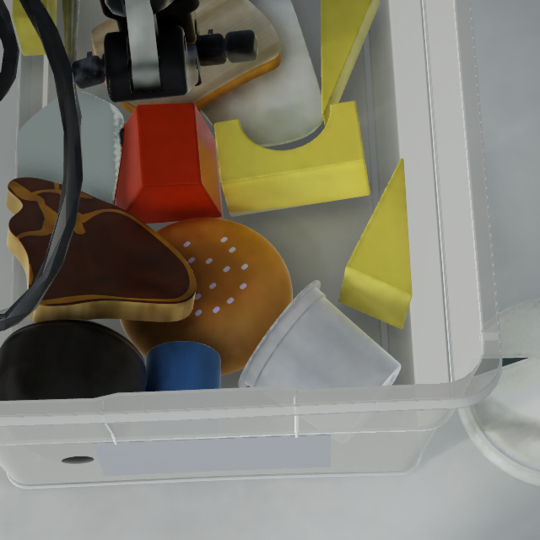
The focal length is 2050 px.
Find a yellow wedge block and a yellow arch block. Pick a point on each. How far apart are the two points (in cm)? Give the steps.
Yellow wedge block: at (380, 265), depth ≈ 77.2 cm
Yellow arch block: at (312, 183), depth ≈ 81.2 cm
Difference across the image ≈ 4.1 cm
Depth difference = 81.2 - 77.2 = 4.0 cm
Straight-line distance = sqrt(difference across the image^2 + depth difference^2) = sqrt(4.1^2 + 4.0^2) = 5.7 cm
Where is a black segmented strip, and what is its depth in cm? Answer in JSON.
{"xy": [223, 49], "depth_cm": 79.2}
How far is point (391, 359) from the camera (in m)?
0.76
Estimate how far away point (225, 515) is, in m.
0.77
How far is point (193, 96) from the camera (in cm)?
84.0
